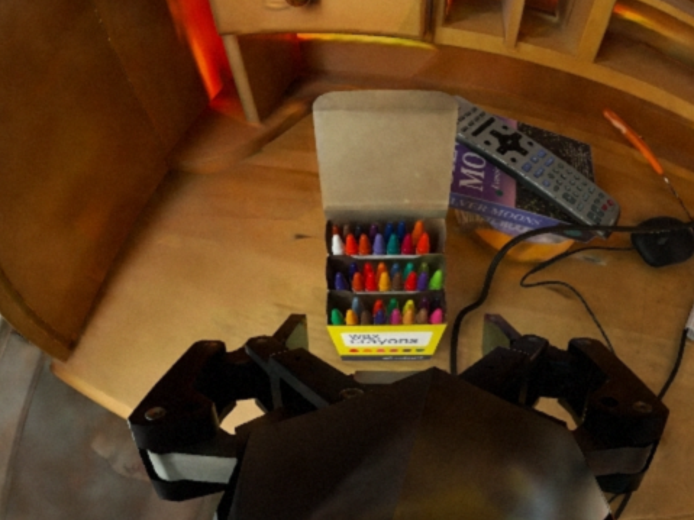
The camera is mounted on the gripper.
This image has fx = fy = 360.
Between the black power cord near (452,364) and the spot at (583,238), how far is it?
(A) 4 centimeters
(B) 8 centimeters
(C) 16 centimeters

(C) 16 centimeters

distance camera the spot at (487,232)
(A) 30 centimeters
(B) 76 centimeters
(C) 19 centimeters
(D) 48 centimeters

(A) 30 centimeters

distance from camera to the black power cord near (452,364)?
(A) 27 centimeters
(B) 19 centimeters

(A) 27 centimeters

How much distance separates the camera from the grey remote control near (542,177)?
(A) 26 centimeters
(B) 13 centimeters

(A) 26 centimeters

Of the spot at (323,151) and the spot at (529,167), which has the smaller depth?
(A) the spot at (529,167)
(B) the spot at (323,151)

(B) the spot at (323,151)

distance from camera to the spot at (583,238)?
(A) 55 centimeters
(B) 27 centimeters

(B) 27 centimeters

